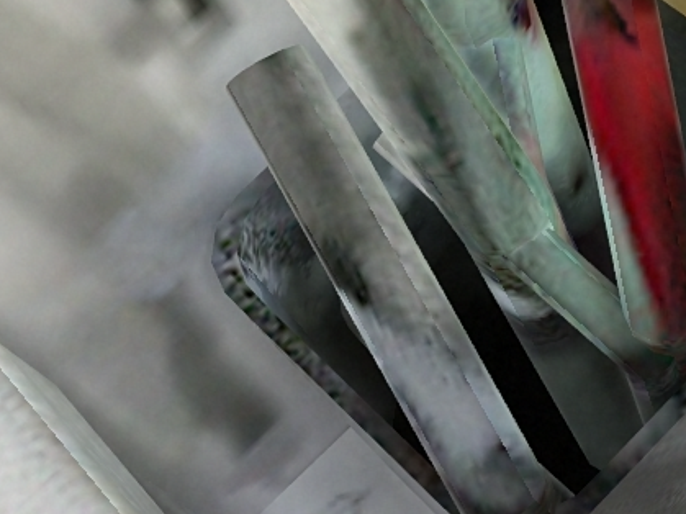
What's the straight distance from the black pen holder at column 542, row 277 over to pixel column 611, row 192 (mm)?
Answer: 16 millimetres.
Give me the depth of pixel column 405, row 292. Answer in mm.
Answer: 210 millimetres.
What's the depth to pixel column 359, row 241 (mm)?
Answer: 210 millimetres.
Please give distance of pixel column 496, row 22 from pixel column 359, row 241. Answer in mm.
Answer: 36 millimetres.
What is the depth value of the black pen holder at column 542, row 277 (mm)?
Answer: 219 millimetres.
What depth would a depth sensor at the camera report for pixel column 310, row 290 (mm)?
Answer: 281 millimetres.
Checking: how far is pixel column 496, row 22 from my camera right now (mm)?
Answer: 216 millimetres.
